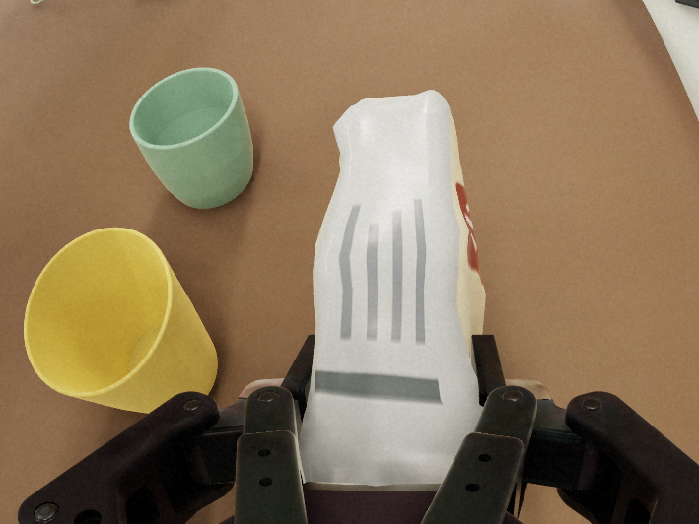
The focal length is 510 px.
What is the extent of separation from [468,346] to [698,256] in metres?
0.215

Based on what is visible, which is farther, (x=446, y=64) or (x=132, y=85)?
(x=132, y=85)

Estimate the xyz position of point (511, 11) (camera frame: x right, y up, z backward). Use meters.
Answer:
(0.133, 0.213, -0.374)

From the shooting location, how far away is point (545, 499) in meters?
0.207

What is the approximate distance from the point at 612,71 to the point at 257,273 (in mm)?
300

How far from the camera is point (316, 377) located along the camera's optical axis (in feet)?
0.424

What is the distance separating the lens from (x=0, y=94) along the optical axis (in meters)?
0.400

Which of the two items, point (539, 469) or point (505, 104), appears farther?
point (505, 104)

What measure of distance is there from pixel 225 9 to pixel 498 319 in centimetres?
35.8

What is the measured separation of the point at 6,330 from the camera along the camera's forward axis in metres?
0.278

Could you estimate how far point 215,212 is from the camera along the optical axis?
0.302 meters

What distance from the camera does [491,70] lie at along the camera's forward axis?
1.114 ft

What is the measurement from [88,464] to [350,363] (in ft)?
0.226

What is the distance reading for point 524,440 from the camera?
95 mm

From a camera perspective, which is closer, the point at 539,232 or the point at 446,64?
the point at 539,232

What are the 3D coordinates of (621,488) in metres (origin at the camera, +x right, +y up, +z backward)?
(0.054, -0.047, -0.085)

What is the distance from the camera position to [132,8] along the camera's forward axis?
0.435 m

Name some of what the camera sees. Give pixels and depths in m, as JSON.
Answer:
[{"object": "yellow cup", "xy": [118, 307], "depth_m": 0.240}, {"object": "green cup", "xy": [180, 141], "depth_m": 0.310}]
